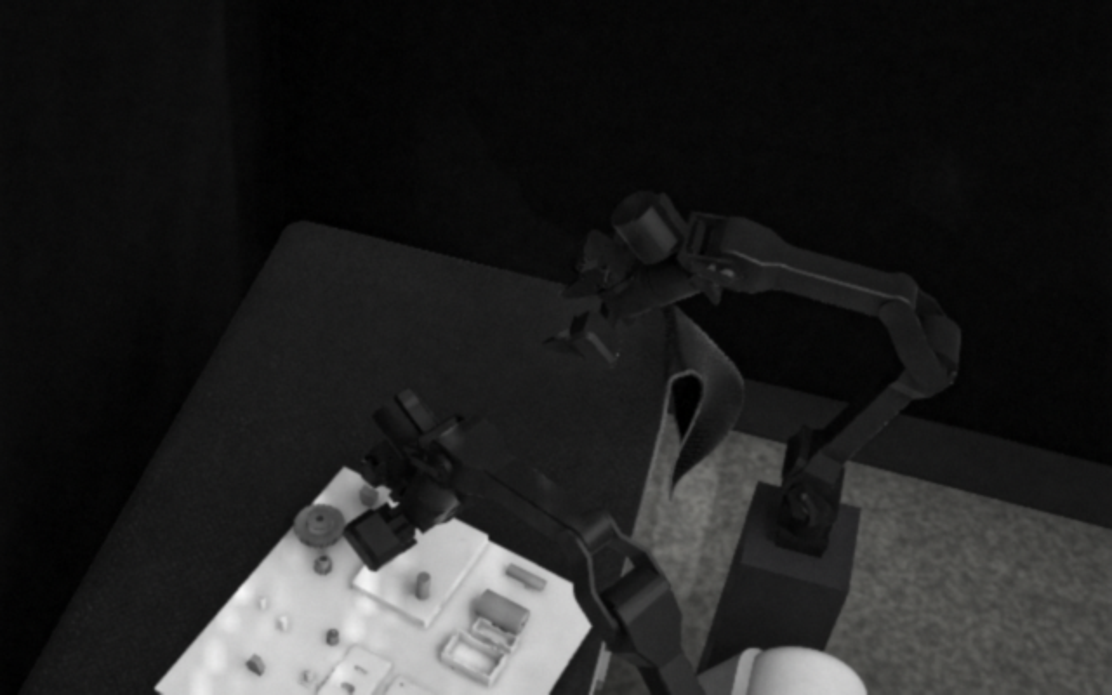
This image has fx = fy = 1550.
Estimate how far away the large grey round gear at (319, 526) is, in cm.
199.8
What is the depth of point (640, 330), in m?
2.222
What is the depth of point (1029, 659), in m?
2.858
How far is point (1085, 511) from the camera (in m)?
3.090
